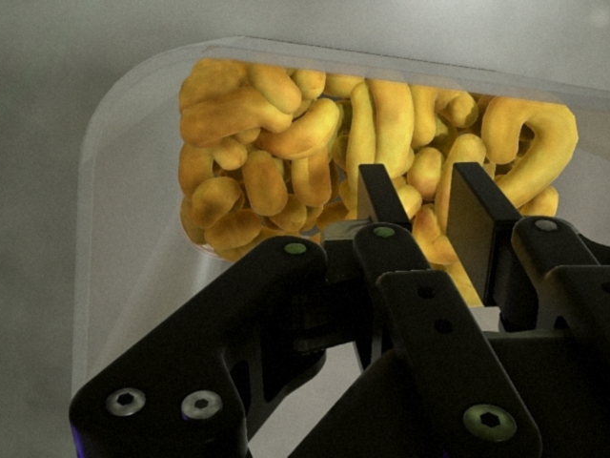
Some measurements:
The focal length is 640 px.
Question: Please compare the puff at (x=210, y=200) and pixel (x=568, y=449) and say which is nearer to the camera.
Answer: pixel (x=568, y=449)

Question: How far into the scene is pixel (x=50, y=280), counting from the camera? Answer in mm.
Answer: 284

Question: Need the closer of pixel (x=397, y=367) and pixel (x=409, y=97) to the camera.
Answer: pixel (x=397, y=367)

